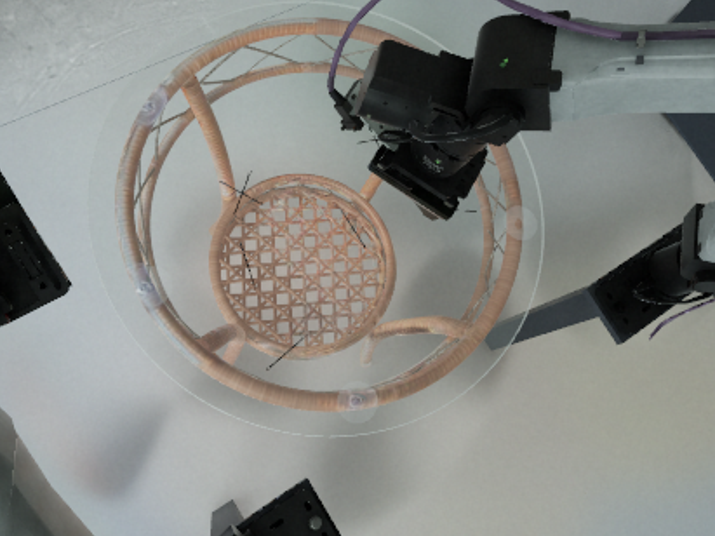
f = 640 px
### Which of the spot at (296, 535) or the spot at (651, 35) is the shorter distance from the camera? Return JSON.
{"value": "spot at (651, 35)"}

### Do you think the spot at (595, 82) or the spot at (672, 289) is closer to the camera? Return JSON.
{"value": "spot at (595, 82)"}

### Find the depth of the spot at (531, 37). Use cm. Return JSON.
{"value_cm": 47.0}

